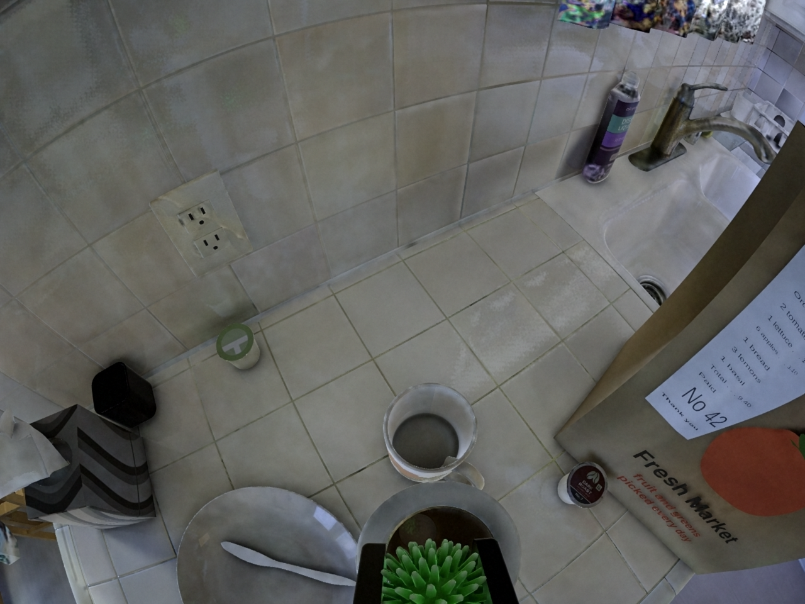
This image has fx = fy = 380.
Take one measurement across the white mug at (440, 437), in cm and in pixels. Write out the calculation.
Real size ~ 7.9 cm
Edge pixels: (386, 444), (477, 433)
Size in the image = sqrt((477 - 386)**2 + (444 - 433)**2) = 92 px
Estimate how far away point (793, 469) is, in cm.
15.2
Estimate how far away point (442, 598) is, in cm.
6.7
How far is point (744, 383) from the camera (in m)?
0.169
